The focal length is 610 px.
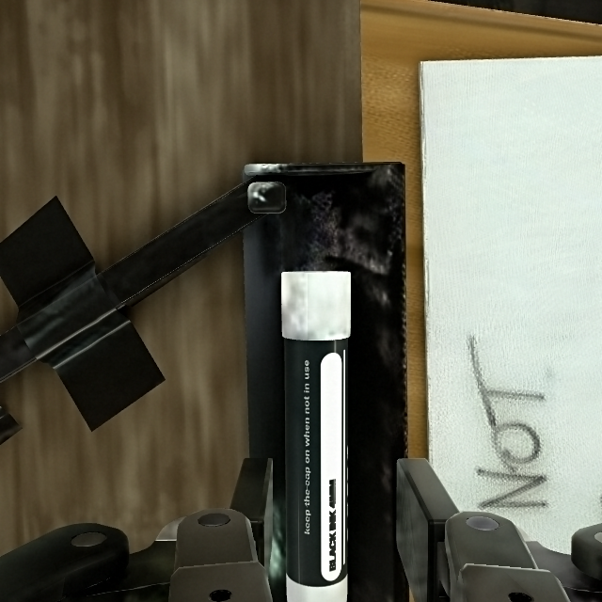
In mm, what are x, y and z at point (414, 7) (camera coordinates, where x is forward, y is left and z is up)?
(361, -67, 172)

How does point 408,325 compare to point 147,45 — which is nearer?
point 147,45

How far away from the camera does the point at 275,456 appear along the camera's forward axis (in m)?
0.170

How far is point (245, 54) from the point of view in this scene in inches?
6.62

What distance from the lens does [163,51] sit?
0.550 ft

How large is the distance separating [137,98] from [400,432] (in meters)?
0.116

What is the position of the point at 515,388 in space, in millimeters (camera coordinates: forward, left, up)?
(372, -131, -53)

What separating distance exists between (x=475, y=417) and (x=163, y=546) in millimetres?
300

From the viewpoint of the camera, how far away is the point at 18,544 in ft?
0.576

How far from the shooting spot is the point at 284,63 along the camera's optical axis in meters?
0.169

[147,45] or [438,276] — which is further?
[438,276]

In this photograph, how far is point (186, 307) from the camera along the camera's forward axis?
0.566 ft

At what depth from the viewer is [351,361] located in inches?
6.68

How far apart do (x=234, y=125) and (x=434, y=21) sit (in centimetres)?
24.5

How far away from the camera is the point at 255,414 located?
0.555 ft

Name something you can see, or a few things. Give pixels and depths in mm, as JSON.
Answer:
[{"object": "marker pen", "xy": [307, 356], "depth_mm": 154}]

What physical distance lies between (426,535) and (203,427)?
0.272 ft
